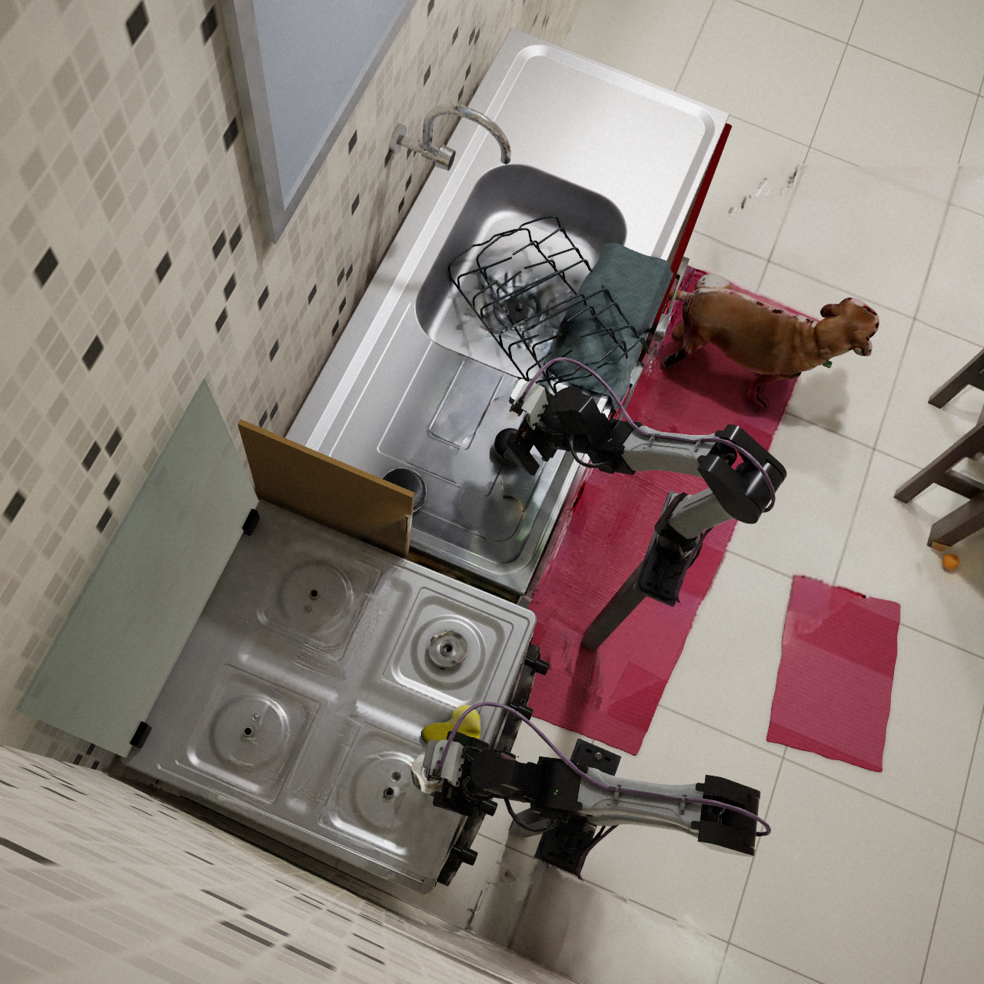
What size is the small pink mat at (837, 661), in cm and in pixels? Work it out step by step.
Real span ≈ 45.9 cm
Endpoints: (823, 757), (849, 589)
Span in the image = √((849 − 823)² + (757 − 589)²) = 170 px
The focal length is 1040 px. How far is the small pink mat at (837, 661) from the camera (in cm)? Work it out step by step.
Depth = focal length × real span ÷ span in the image = 1040 × 45.9 ÷ 170 = 280.8 cm
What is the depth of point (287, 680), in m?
1.796
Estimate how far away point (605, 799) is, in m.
1.493
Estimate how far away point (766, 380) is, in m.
2.919
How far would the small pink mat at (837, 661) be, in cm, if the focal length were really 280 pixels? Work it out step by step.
Depth = focal length × real span ÷ span in the image = 280 × 45.9 ÷ 170 = 75.6 cm
